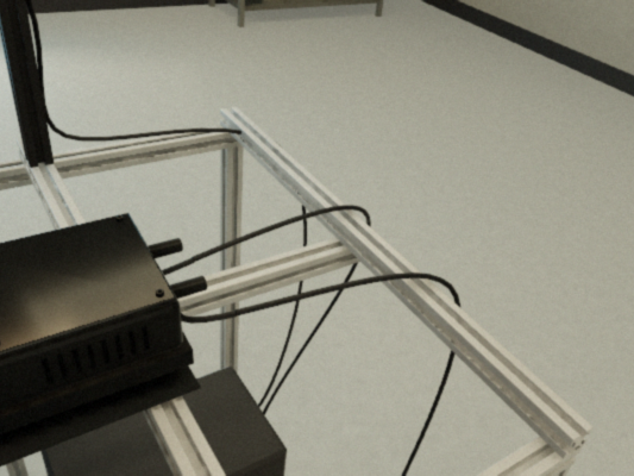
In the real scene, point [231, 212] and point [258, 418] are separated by 26 centimetres, point to point.
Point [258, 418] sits 78 centimetres from the camera.
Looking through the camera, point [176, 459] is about 33 centimetres away.
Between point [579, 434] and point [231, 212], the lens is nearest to point [579, 434].
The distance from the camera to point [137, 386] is 36 centimetres.
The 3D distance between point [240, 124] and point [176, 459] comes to 41 centimetres.
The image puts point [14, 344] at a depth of 30 centimetres.
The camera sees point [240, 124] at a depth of 67 centimetres.
